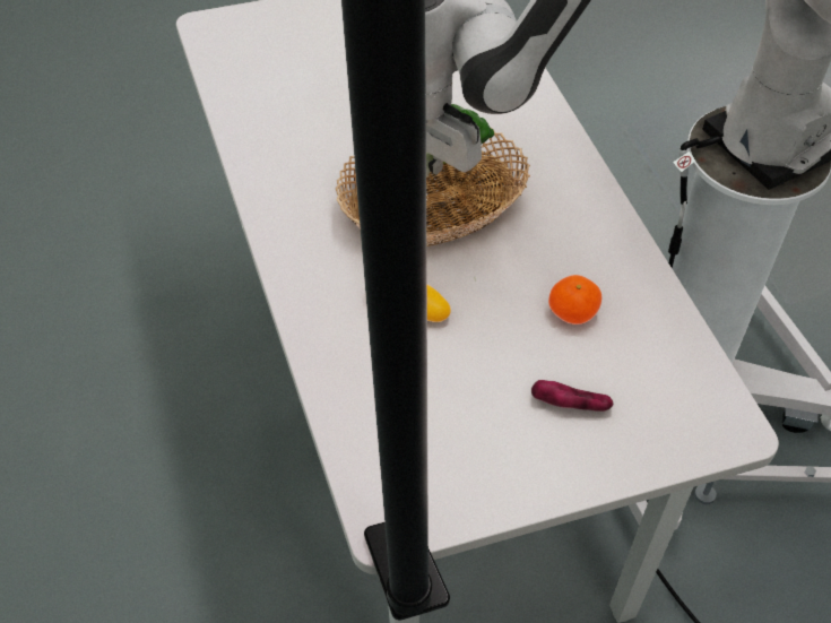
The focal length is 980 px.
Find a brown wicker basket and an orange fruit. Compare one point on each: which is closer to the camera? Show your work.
Brown wicker basket: pixel (466, 192), depth ≈ 158.3 cm
Orange fruit: pixel (563, 300), depth ≈ 139.9 cm
Depths: 139.9 < 158.3
Closer to the camera: orange fruit
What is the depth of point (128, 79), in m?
2.928
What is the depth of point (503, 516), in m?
1.246
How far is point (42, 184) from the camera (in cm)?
265.7
